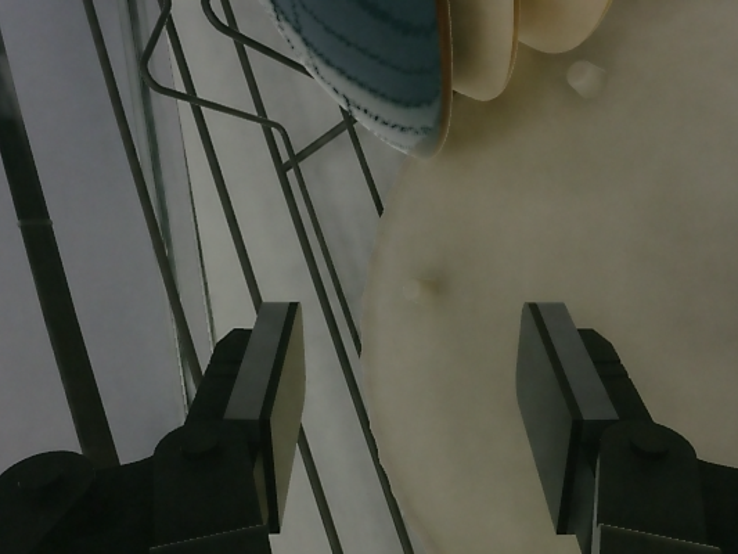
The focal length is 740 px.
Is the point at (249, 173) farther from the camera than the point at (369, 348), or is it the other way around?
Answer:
point at (249, 173)
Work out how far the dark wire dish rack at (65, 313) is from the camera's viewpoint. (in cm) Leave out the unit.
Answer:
23.3
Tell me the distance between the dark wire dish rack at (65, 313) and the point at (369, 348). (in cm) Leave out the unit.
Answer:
9.5
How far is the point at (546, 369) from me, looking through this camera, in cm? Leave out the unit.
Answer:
11.9
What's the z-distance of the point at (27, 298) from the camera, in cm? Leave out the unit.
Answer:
41.4
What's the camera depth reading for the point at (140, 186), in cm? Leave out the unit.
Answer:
25.9
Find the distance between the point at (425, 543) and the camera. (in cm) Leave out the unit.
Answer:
20.6
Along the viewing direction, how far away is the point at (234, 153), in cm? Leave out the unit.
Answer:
34.9
